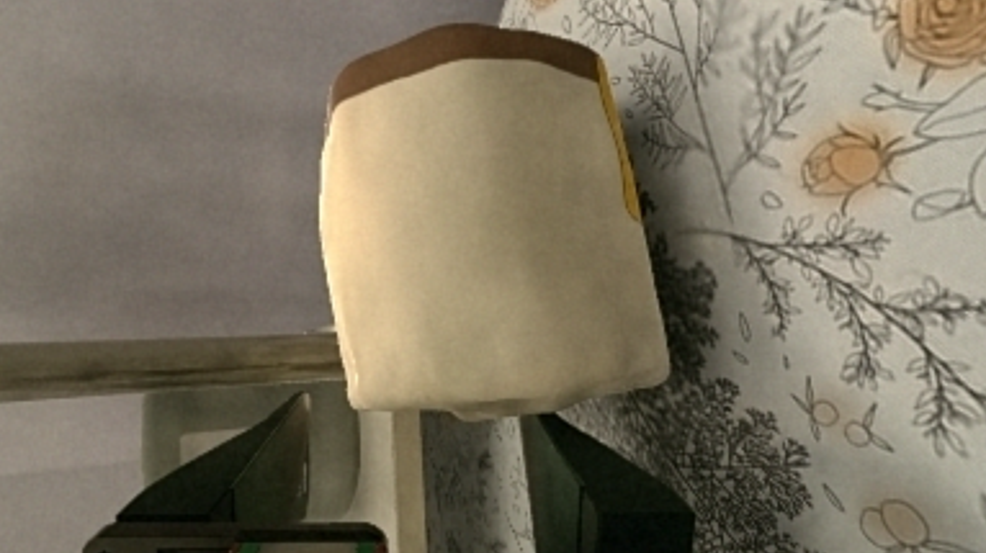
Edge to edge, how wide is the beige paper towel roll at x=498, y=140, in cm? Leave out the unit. 10.2
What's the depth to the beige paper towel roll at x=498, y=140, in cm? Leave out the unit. 15.4
